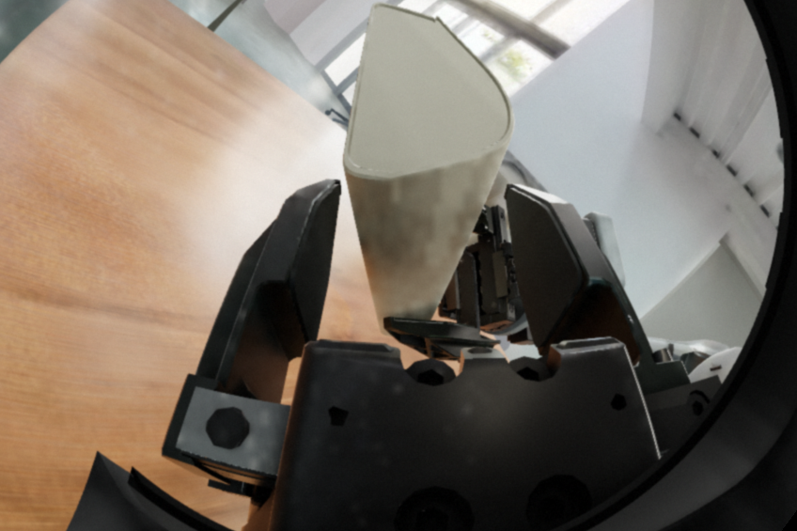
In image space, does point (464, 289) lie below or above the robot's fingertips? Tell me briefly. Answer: Point (464, 289) appears below the robot's fingertips in the photo.
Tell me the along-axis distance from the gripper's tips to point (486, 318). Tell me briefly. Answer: Roughly 0.029 meters.
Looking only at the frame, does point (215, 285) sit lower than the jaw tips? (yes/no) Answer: Yes.
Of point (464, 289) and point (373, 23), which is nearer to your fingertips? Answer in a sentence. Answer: Go with point (373, 23).
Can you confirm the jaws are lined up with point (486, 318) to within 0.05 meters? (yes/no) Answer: no
